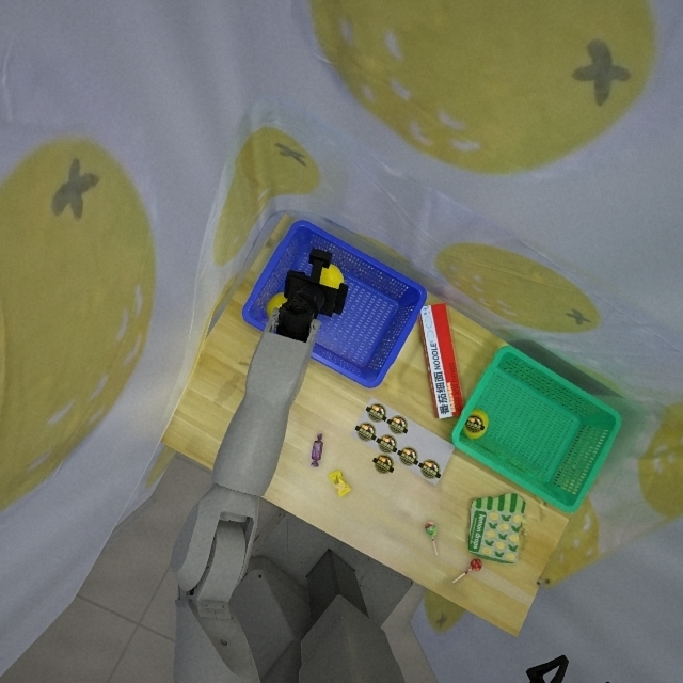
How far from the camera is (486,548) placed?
113.1 centimetres

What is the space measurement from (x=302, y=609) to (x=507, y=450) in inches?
32.25

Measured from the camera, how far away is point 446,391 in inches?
44.11

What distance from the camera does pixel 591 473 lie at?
1.069 metres

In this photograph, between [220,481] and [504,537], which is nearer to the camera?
[220,481]

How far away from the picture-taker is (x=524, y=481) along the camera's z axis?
1.049 m

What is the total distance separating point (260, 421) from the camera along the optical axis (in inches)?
30.81

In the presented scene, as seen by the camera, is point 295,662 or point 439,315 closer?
point 439,315

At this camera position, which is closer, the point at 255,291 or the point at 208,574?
the point at 208,574

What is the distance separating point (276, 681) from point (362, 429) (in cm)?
72.8

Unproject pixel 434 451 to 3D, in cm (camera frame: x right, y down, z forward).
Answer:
(23.0, 27.2, 113.6)

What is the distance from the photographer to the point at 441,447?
113.7 cm

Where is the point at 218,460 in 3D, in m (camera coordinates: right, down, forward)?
(-0.208, 0.201, 0.779)

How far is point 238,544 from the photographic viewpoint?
75.0cm

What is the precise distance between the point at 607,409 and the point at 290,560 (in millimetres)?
1095

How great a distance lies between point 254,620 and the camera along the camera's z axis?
138.1cm

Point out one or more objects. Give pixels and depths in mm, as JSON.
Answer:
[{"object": "green plastic basket", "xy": [519, 443], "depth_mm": 1159}, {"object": "blue plastic basket", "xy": [370, 320], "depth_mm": 1139}, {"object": "red noodle box", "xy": [430, 315], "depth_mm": 1129}, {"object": "label sheet", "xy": [381, 431], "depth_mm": 1127}, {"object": "green candy bag", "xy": [493, 526], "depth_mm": 1130}]

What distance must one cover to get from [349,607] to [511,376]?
713mm
